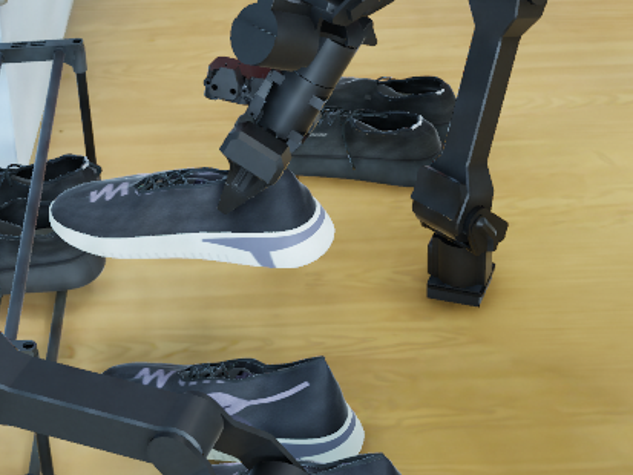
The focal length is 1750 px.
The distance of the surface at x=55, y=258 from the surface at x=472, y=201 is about 0.5 meters.
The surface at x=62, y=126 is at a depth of 2.3 meters.
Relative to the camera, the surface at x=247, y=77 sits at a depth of 1.7 meters.
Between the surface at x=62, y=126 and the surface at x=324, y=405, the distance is 0.8 meters.
